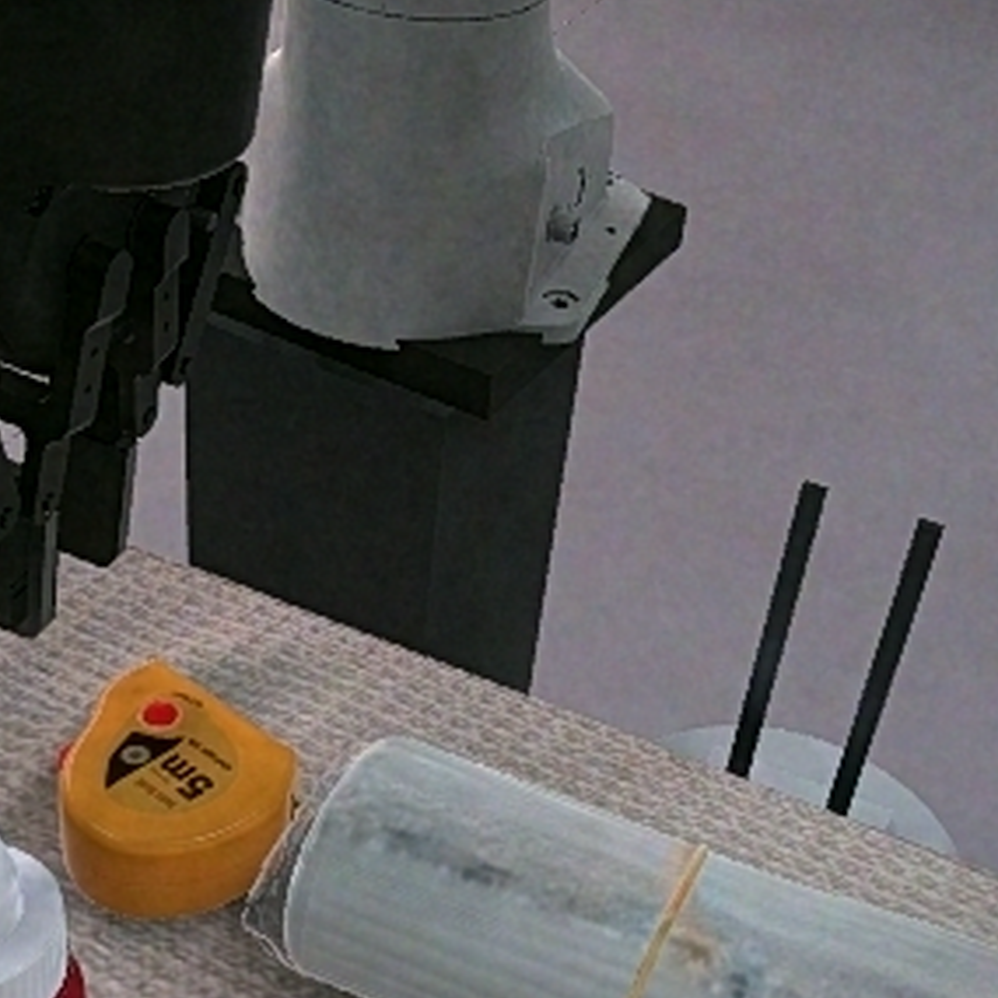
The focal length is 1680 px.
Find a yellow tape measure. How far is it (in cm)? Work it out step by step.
Position in the image: (194, 838)
Edges: (98, 905), (230, 709)
Span in pixels = sqrt((230 - 98)**2 + (905 - 709)**2) = 236 px
Actual span ~ 7.0 cm
Distance from the camera = focal length * actual span / span in pixels = 1680 * 7.0 / 236 = 49.8 cm
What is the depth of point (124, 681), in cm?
52.1
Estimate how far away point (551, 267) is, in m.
0.778
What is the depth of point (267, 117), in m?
0.734
